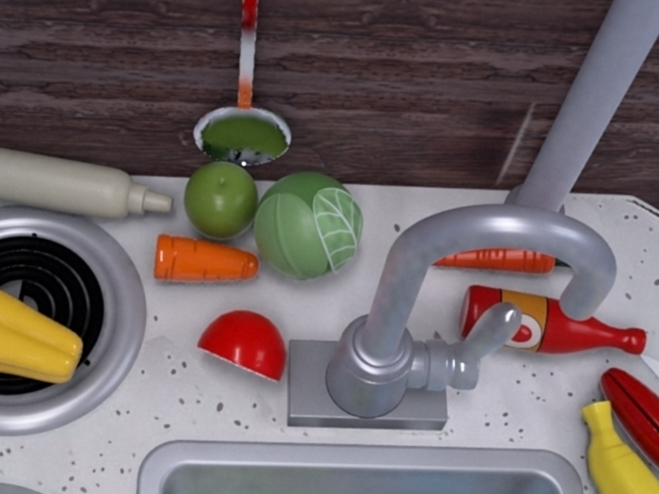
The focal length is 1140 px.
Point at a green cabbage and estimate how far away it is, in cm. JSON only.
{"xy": [300, 237], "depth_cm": 66.1}
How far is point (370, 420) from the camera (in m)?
0.664
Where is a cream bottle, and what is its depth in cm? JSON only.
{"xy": [51, 175], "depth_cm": 69.5}
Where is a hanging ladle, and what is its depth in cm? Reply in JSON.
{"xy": [220, 139], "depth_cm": 69.4}
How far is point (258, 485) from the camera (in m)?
0.685
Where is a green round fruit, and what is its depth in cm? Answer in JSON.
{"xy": [214, 216], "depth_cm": 68.6}
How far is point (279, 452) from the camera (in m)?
0.666
